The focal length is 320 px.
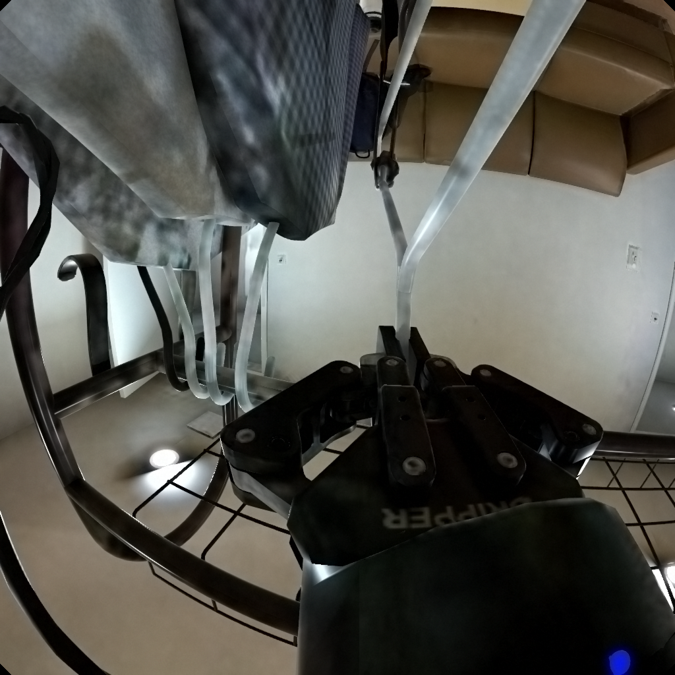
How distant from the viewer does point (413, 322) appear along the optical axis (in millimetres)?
1967

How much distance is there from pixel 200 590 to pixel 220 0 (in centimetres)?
25.1

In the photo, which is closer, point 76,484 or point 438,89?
point 76,484

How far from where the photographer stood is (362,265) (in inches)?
78.17

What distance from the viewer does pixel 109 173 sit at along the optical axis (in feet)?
0.427

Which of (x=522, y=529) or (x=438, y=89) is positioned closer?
(x=522, y=529)

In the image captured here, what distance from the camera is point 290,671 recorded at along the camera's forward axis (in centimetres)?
62.8

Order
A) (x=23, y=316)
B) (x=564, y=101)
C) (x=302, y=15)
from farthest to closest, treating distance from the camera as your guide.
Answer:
(x=564, y=101), (x=302, y=15), (x=23, y=316)

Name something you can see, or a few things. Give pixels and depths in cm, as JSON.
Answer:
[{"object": "checkered garment", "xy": [264, 113], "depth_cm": 12.6}, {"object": "clothes rack", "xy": [132, 546], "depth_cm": 12.7}]

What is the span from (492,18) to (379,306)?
1.702 meters

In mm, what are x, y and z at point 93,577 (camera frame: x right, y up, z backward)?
(-981, -966, -774)

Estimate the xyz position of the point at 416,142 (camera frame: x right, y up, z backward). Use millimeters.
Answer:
(427, 1056, -1501)

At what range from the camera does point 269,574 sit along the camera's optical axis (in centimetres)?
102.0

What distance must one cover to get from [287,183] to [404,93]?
153.5 centimetres

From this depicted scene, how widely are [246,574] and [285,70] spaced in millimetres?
1426

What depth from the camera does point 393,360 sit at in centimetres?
12.4

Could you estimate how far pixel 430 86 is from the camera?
4.223 ft

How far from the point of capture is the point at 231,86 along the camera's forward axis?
97mm
